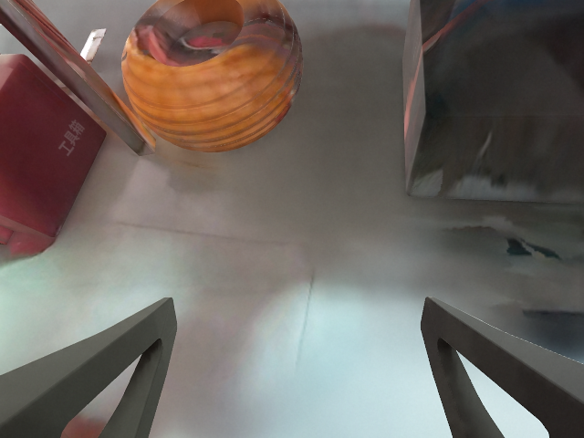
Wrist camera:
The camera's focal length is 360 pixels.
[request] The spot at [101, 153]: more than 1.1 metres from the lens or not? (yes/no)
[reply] No
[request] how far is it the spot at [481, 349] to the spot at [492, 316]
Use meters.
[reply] 0.489
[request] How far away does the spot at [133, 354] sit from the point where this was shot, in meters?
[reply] 0.097
